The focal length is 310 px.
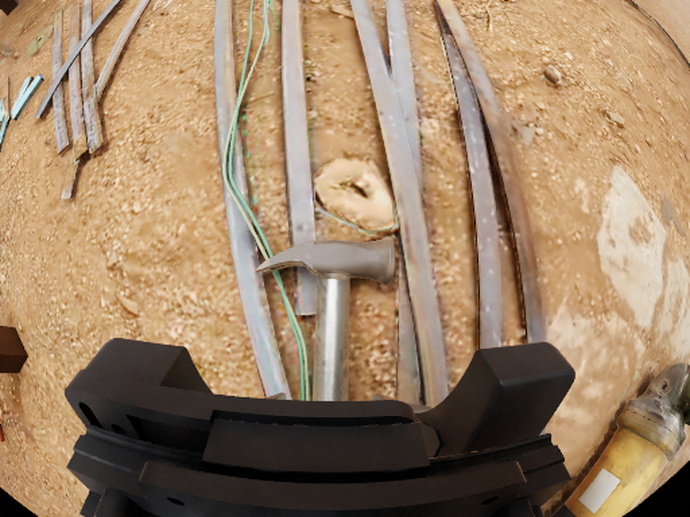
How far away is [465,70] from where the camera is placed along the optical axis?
0.756 ft

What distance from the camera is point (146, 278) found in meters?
0.210

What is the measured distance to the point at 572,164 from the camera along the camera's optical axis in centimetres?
22.3

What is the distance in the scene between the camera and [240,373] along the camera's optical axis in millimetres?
206

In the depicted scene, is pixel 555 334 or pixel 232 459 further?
pixel 555 334

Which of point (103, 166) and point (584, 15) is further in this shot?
point (584, 15)

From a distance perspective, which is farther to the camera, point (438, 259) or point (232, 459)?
point (438, 259)

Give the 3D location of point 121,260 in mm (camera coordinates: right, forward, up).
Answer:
(-184, 210, -2)

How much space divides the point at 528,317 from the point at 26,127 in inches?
23.06

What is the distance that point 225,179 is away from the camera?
203mm

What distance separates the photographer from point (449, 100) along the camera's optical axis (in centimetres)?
23.3

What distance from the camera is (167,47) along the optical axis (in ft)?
0.767

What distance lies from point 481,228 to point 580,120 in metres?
0.193

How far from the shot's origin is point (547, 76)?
233 millimetres

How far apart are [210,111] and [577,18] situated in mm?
507

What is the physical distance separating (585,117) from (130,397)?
0.394 meters

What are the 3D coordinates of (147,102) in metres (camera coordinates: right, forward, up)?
(-0.187, 0.226, 0.148)
